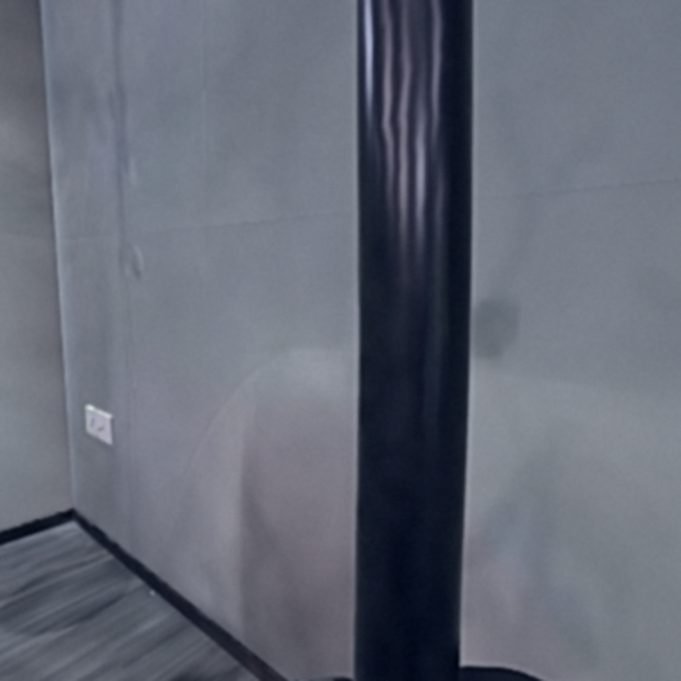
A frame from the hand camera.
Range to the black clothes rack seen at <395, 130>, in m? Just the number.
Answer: 0.065
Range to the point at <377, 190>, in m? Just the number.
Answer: 0.066
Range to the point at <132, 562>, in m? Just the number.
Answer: 1.170
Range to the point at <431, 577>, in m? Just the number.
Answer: 0.060
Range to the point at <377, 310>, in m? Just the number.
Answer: 0.065
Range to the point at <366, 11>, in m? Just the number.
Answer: 0.071
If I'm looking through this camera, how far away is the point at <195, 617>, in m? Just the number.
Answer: 0.962
